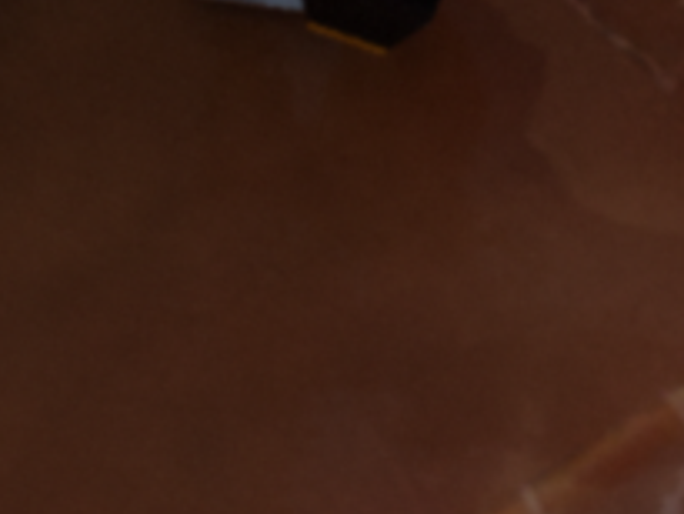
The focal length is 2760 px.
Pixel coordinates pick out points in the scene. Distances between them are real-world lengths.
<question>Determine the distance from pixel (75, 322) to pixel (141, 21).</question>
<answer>0.159 m</answer>
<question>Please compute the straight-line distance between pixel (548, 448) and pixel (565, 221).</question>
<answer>0.109 m</answer>
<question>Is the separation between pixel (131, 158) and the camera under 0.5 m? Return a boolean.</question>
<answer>false</answer>
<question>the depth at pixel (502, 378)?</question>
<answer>1.095 m</answer>
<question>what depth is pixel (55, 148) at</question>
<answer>1.157 m</answer>
